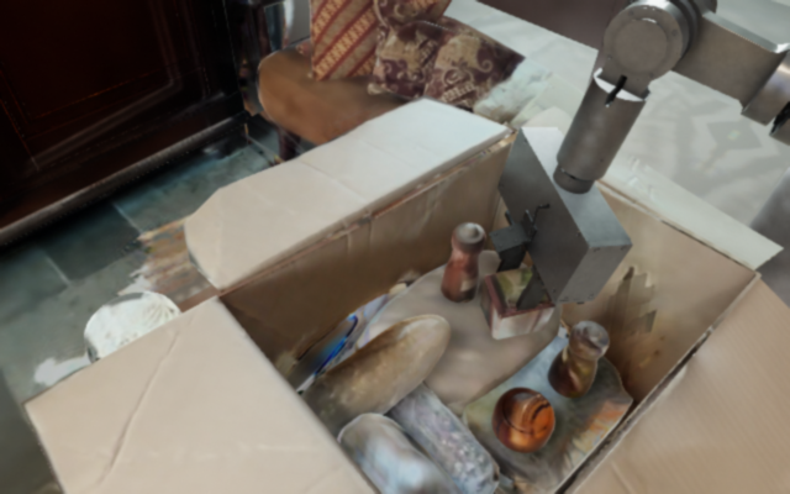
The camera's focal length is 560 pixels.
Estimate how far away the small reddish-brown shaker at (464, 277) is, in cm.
71.6
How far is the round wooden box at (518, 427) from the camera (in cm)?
62.1
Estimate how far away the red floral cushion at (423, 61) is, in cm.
125.0
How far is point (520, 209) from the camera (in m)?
0.585
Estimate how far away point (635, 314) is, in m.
0.716
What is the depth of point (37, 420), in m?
0.402
